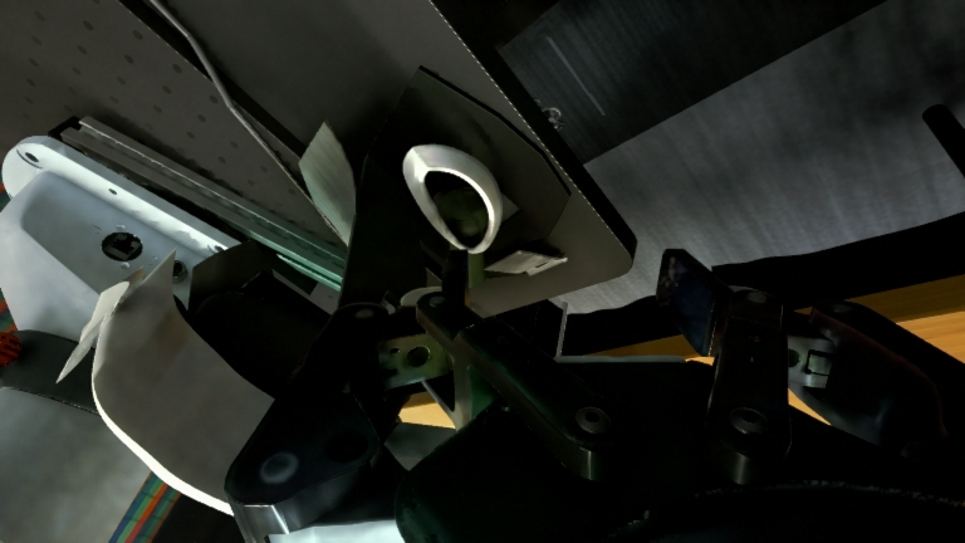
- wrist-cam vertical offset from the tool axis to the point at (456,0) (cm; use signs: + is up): 10.3
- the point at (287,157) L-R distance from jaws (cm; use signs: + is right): -17.1
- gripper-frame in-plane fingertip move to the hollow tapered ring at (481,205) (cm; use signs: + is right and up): [-2.8, -1.7]
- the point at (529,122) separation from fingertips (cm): 13.1
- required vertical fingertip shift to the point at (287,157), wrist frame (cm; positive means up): 1.0
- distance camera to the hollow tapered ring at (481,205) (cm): 30.5
